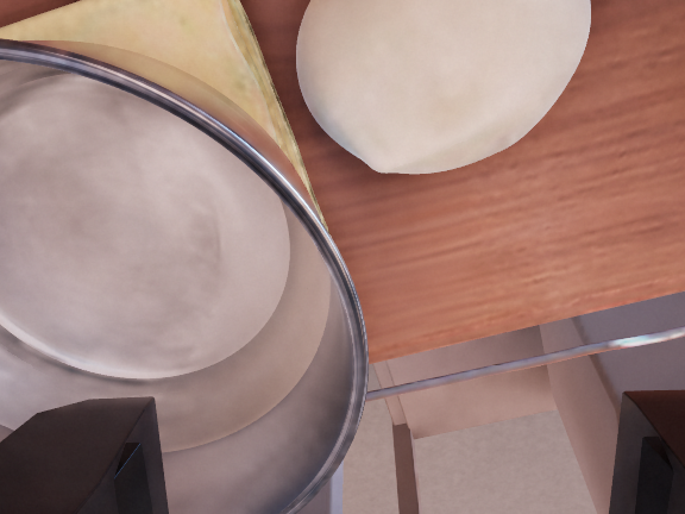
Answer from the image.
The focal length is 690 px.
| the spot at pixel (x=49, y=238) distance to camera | 0.17 m. |
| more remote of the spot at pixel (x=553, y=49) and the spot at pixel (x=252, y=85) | The spot at pixel (x=252, y=85). |
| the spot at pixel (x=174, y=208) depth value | 0.16 m. |
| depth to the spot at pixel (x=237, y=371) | 0.18 m. |
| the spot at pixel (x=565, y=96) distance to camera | 0.16 m. |
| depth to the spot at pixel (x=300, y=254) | 0.17 m. |
